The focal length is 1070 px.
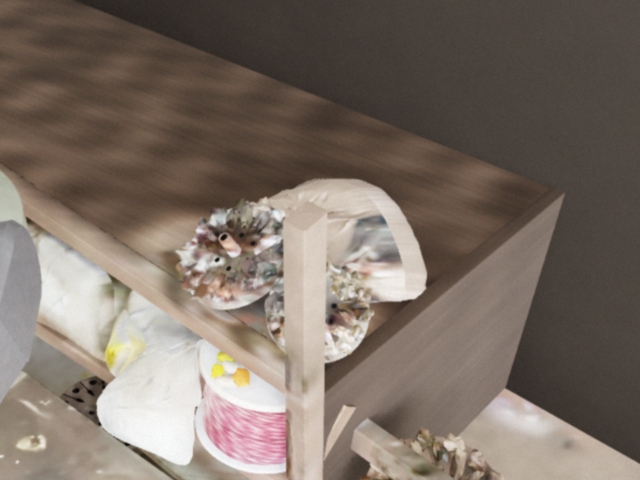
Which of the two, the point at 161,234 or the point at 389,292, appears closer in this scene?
the point at 389,292

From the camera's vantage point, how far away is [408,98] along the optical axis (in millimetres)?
1378

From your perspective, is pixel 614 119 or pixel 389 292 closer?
pixel 389 292

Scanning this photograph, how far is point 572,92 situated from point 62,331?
24.99 inches

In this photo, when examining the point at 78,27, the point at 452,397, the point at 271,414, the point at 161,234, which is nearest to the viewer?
the point at 271,414

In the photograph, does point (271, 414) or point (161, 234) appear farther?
point (161, 234)

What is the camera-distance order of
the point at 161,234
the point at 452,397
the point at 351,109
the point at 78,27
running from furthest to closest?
the point at 78,27
the point at 351,109
the point at 452,397
the point at 161,234

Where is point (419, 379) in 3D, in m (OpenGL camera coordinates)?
(0.107, -0.152, -1.158)

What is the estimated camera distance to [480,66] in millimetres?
1294

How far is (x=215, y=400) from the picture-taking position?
1030 mm

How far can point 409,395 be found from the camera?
1.154 m

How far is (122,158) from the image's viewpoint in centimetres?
128.7

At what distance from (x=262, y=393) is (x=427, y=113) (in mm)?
512

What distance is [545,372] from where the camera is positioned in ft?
4.675

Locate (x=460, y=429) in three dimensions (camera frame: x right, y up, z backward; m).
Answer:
(0.181, -0.245, -1.383)

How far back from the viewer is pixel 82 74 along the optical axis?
1.474 m

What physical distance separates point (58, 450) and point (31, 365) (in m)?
0.298

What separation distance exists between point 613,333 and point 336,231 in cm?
41.7

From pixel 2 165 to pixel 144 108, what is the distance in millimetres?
225

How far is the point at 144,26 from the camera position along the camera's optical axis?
162.3cm

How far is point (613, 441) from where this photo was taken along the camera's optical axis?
1.403 metres

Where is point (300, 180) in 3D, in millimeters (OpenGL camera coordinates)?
(-24, 71, -1274)

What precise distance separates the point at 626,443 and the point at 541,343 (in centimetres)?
16.7
